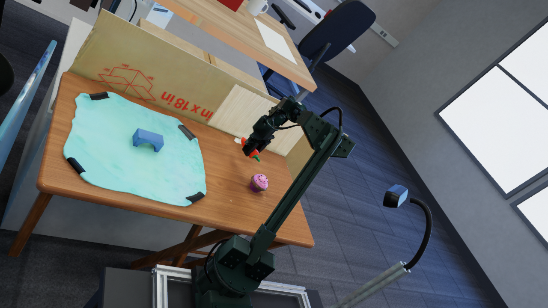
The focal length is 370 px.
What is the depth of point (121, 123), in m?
0.812
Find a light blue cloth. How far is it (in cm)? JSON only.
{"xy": [171, 177], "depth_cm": 79.9}
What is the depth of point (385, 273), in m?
0.684
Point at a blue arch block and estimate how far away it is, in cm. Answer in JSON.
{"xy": [139, 133], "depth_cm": 78.2}
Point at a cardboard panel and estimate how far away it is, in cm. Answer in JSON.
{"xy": [224, 101], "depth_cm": 99.6}
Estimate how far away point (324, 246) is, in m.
2.293
